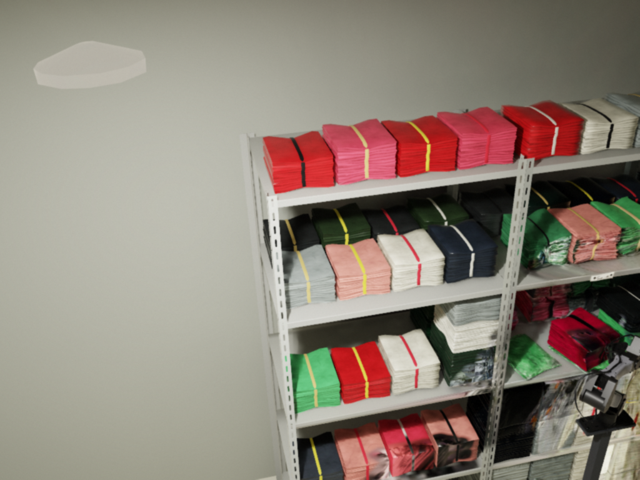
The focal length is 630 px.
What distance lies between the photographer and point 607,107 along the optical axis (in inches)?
92.04

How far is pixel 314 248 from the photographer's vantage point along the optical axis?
2500 millimetres

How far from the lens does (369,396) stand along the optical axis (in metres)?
2.638

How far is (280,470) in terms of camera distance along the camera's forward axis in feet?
11.544

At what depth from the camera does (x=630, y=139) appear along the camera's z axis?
227.5 cm

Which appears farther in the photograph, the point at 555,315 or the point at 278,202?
the point at 555,315

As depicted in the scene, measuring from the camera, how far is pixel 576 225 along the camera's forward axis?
8.391 feet

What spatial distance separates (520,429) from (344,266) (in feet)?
3.985

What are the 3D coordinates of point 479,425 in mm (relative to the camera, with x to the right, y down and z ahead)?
(755, 879, 2995)

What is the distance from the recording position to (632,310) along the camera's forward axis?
276.9 cm

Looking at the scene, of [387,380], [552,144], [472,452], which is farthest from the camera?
[472,452]

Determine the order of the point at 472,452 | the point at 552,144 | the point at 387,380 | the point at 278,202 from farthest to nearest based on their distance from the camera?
the point at 472,452 > the point at 387,380 > the point at 552,144 > the point at 278,202

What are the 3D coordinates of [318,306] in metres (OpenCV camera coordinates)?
(-0.006, 0.249, 2.373)

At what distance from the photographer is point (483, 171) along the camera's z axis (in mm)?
2180

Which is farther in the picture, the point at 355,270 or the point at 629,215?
the point at 629,215

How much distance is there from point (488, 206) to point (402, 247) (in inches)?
20.17

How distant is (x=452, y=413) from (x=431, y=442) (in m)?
0.180

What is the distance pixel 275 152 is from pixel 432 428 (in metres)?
1.606

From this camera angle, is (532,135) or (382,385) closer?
(532,135)

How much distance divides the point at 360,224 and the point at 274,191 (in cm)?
59.8

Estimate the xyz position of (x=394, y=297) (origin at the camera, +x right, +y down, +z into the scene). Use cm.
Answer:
(28.1, 21.9, 240.3)

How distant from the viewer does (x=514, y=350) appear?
2.848m

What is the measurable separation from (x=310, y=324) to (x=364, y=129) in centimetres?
72.7
